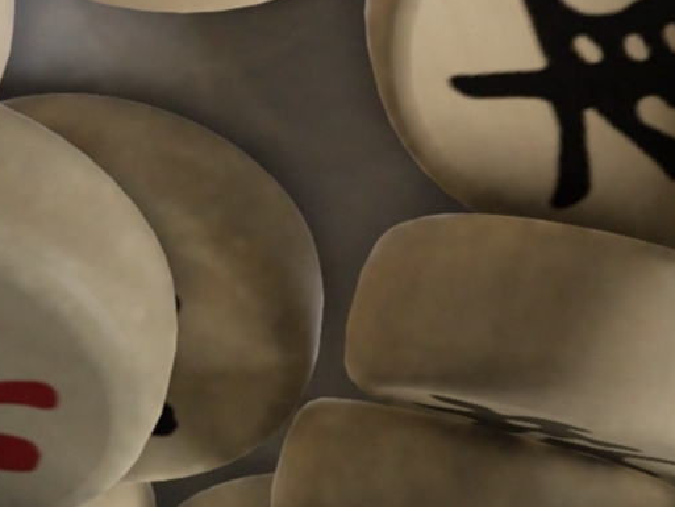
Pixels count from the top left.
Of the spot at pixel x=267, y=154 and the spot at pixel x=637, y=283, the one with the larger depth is the spot at pixel x=267, y=154.
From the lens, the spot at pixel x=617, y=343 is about 102 mm away.
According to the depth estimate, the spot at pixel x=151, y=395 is 114 mm from the camera.
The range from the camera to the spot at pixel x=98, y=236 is 108 mm.
